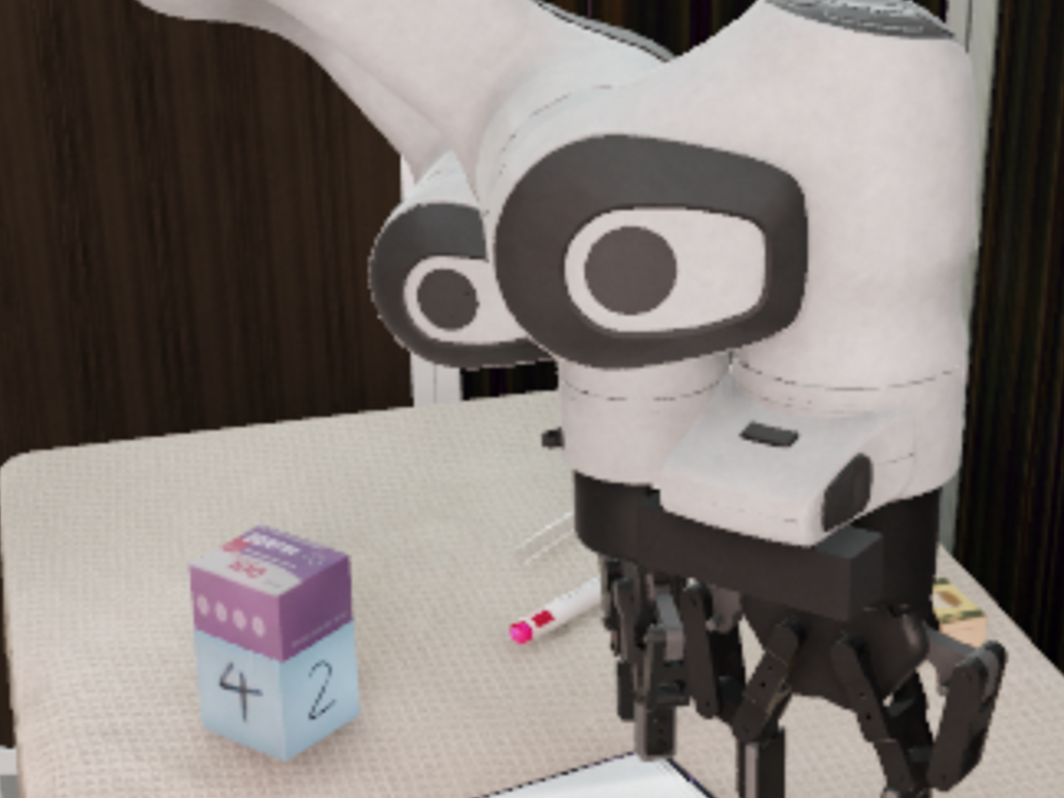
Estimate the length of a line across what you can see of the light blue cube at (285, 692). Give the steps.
Actual size ≈ 9.6 cm
Edge pixels: (200, 698), (357, 688)
Size in pixels = sqrt((357 - 200)^2 + (698 - 688)^2) = 157 px
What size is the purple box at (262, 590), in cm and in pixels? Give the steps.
Actual size ≈ 10.4 cm
Edge pixels: (187, 565), (352, 620)
Size in pixels = sqrt((352 - 187)^2 + (620 - 565)^2) = 174 px
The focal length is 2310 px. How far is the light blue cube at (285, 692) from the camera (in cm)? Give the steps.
Depth = focal length * actual size / size in pixels = 2310 * 9.6 / 157 = 141.2 cm
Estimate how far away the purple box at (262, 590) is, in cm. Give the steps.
Depth = focal length * actual size / size in pixels = 2310 * 10.4 / 174 = 138.1 cm
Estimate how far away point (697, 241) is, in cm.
79.4
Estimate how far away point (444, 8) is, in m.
0.88
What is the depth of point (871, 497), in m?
0.84
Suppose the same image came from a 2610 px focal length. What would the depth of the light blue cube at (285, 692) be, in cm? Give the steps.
Depth = focal length * actual size / size in pixels = 2610 * 9.6 / 157 = 159.6 cm
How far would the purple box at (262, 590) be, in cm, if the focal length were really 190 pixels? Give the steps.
Depth = focal length * actual size / size in pixels = 190 * 10.4 / 174 = 11.4 cm
